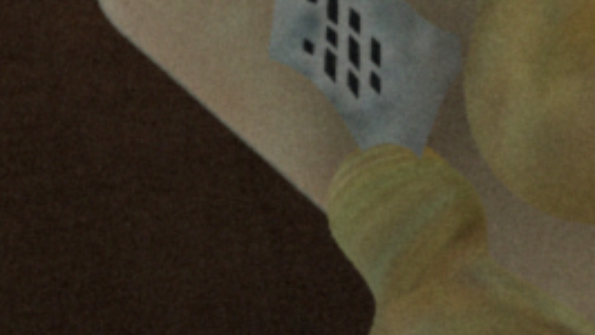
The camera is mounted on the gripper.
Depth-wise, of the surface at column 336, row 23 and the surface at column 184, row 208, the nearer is the surface at column 336, row 23.
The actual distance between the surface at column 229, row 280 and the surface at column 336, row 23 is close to 6.1 inches.
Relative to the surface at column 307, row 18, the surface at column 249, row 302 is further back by 5.9 inches.
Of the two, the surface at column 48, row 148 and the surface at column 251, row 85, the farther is the surface at column 48, row 148.
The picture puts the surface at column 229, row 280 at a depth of 11.2 inches.
